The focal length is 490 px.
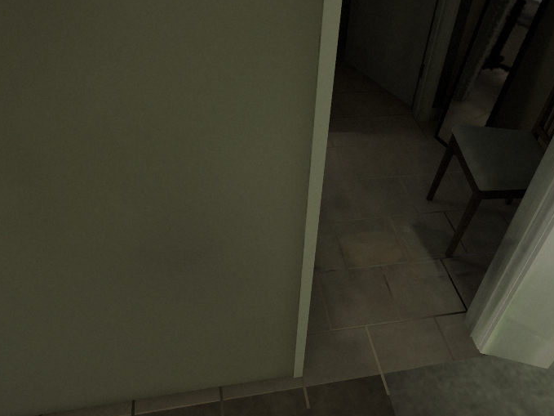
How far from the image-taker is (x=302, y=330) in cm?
167.9

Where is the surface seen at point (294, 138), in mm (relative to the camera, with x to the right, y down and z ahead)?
(40, -159, 1126)

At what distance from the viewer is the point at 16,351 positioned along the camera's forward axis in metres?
1.51

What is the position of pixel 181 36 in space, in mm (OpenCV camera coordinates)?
(-176, -319, 925)

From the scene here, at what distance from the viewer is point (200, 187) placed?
118.5 centimetres

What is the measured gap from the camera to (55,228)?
1203 millimetres

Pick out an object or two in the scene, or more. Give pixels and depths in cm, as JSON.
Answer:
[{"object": "chair", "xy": [498, 164], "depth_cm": 211.3}]

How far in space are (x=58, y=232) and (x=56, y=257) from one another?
89mm

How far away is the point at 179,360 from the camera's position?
1699 millimetres

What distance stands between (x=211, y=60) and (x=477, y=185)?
1512 millimetres

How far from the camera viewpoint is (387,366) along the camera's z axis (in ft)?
6.38

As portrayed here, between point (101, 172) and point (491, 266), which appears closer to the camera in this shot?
point (101, 172)

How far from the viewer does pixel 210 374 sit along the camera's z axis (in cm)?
180.4

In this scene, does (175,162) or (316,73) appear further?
(175,162)

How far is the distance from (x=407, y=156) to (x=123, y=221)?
2117 mm

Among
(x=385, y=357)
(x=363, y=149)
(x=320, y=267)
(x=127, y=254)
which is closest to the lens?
(x=127, y=254)

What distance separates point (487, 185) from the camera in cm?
205.0

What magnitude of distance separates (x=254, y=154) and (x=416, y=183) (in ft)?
6.03
